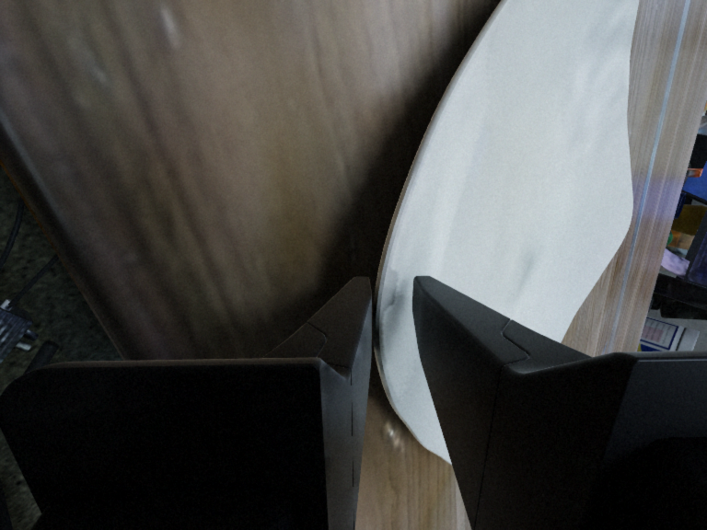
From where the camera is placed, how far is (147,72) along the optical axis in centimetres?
7.3

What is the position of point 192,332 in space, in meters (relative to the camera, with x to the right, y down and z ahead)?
(-0.036, 0.015, 0.093)

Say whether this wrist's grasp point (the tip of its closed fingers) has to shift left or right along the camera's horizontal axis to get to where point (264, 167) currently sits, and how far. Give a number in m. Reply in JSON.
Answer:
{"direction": "left", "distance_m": 0.029}

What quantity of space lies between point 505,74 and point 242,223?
10.4 centimetres

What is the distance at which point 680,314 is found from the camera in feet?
3.216

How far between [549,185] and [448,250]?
0.096 meters

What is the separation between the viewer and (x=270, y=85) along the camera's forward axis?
90 millimetres

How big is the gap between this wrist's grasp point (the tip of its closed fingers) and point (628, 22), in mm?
185

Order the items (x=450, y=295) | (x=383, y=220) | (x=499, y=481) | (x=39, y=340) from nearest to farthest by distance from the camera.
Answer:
1. (x=499, y=481)
2. (x=450, y=295)
3. (x=383, y=220)
4. (x=39, y=340)

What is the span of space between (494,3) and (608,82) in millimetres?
103

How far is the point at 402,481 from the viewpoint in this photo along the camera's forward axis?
195 millimetres

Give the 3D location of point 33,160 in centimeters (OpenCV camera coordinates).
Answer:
(-5.0, -1.6, 6.5)

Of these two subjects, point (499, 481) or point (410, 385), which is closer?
point (499, 481)

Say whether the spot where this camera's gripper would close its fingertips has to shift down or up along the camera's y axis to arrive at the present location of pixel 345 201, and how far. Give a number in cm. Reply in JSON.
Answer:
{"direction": "up", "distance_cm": 2.6}

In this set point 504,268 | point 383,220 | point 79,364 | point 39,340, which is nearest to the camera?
point 79,364

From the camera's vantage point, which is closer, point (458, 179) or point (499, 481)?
point (499, 481)

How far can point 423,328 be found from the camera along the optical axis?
95 mm

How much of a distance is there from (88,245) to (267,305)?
0.044 meters

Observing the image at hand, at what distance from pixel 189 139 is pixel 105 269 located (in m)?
0.029

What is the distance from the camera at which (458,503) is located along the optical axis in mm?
265

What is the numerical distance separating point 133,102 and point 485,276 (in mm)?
153

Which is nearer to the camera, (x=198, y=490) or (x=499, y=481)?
(x=198, y=490)

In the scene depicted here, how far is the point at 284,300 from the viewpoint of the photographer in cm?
11.0

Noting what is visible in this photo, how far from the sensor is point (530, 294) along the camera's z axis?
0.768 feet

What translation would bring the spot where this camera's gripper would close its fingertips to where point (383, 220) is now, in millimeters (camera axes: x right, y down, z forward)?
(1, -22, 21)

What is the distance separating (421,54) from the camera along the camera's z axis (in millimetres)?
123

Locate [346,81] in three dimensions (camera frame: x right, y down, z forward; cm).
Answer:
(-0.2, -4.7, 10.5)
